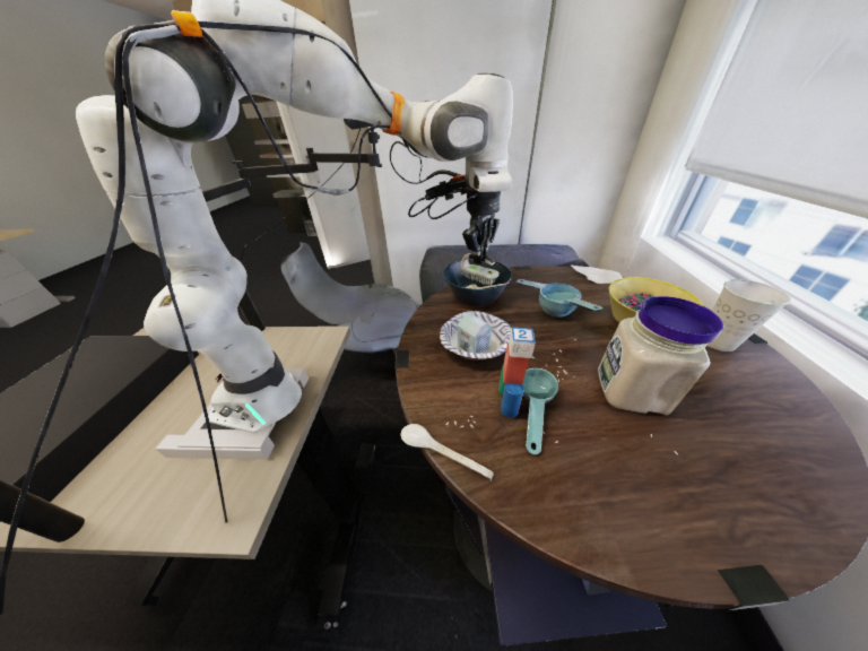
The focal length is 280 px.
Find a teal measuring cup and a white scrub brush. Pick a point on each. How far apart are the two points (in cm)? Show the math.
Teal measuring cup: pixel (535, 390), depth ≈ 49.7 cm
White scrub brush: pixel (486, 272), depth ≈ 71.0 cm
Offset in the image plane ≈ 25.4 cm
Depth offset = 71.0 - 49.7 = 21.3 cm
Distance = sqrt(offset in the image plane^2 + depth offset^2) = sqrt(25.4^2 + 21.3^2) = 33.1 cm
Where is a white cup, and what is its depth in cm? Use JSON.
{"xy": [751, 297], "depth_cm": 54.7}
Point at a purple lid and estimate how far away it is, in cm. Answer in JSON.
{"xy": [689, 326], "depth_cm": 39.2}
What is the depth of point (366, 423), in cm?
169.0
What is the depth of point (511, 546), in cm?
67.2
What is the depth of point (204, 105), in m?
0.329
